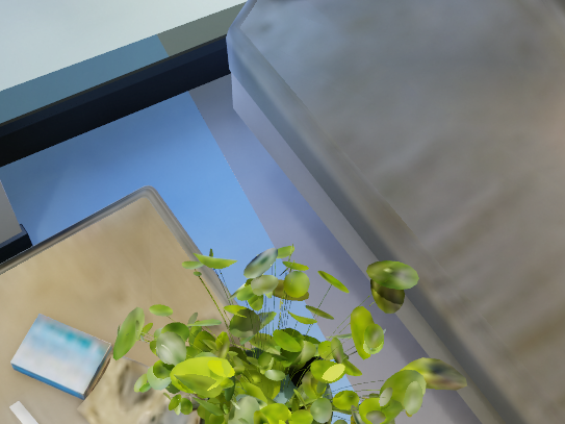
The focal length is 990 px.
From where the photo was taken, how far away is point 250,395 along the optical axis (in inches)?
41.49

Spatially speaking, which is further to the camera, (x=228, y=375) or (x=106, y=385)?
(x=106, y=385)

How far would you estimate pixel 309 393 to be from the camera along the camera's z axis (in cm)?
103.8

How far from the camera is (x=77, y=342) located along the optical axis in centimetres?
125.4

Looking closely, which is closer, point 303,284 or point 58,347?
point 303,284

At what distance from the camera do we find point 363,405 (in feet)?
3.302

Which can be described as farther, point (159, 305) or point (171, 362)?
point (159, 305)

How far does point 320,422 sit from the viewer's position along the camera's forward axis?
1.023m

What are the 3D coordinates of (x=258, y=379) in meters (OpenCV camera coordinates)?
(-0.027, 0.191, 1.133)

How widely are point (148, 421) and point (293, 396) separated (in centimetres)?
21.4

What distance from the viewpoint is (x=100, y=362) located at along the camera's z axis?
4.073ft

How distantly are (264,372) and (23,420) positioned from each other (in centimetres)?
35.3

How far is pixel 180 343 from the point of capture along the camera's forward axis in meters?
1.026

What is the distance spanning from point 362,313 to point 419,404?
114 mm

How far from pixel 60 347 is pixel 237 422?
1.081 feet

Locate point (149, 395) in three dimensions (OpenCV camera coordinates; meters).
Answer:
(-0.163, 0.225, 1.214)

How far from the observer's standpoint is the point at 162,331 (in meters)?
1.038
